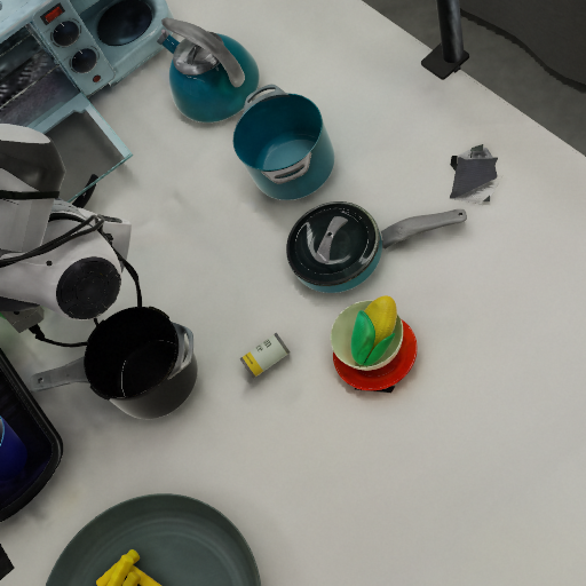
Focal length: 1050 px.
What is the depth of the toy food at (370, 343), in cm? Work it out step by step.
True size ≈ 4.2 cm
Opposite edges: (352, 331), (384, 353)
Apparent size = √((384 − 352)² + (353 − 331)²) = 39 px
Depth = focal length × true size ÷ apparent size = 1050 × 4.2 ÷ 39 = 113.1 cm
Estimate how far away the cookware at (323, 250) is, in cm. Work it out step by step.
True size ≈ 11.0 cm
Opposite edges: (299, 275), (364, 210)
Apparent size = √((364 − 299)² + (275 − 210)²) = 92 px
Depth = focal length × true size ÷ apparent size = 1050 × 11.0 ÷ 92 = 125.5 cm
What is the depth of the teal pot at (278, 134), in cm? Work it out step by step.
True size ≈ 14.7 cm
Opposite edges: (252, 92), (315, 190)
Apparent size = √((315 − 252)² + (190 − 92)²) = 117 px
Depth = focal length × true size ÷ apparent size = 1050 × 14.7 ÷ 117 = 131.9 cm
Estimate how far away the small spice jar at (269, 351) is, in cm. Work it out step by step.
True size ≈ 5.2 cm
Opposite edges: (246, 368), (283, 342)
Apparent size = √((283 − 246)² + (368 − 342)²) = 45 px
Depth = focal length × true size ÷ apparent size = 1050 × 5.2 ÷ 45 = 121.3 cm
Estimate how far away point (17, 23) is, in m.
1.317
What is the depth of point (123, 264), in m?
1.222
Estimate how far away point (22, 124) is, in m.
1.461
